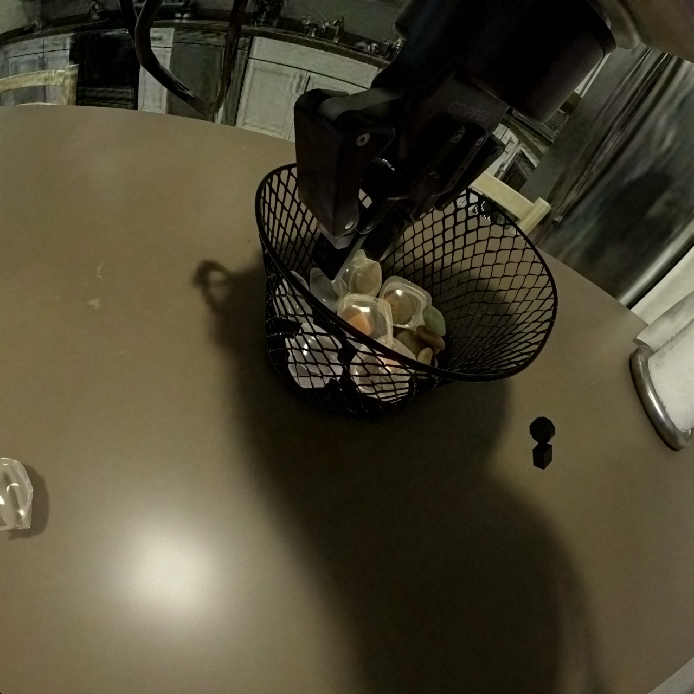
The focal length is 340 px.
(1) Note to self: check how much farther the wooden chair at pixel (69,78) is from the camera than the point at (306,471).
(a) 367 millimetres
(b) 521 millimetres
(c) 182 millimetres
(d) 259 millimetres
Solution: (d)
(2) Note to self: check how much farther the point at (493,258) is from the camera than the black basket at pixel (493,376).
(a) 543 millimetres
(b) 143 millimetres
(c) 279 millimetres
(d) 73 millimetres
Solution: (c)
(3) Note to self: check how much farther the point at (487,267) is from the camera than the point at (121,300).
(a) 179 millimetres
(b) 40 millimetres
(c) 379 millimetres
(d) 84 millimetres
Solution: (a)
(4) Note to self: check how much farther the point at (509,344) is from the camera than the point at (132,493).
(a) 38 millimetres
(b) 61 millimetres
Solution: (a)
